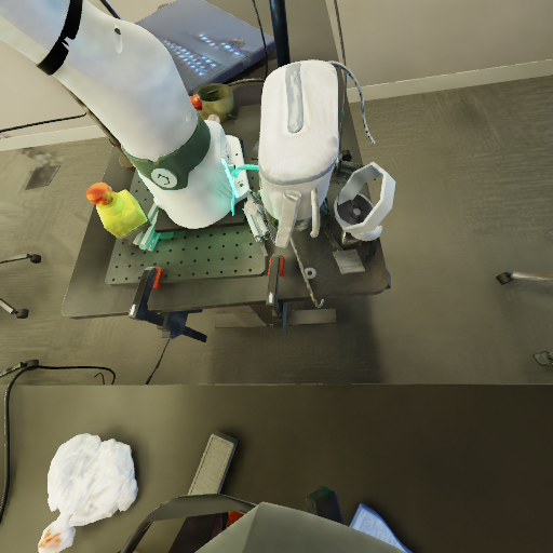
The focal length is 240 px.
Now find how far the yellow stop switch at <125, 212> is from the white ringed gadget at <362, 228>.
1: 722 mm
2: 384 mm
2

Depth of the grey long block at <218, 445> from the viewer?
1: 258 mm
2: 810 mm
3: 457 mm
3

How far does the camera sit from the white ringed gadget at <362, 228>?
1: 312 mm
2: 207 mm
1

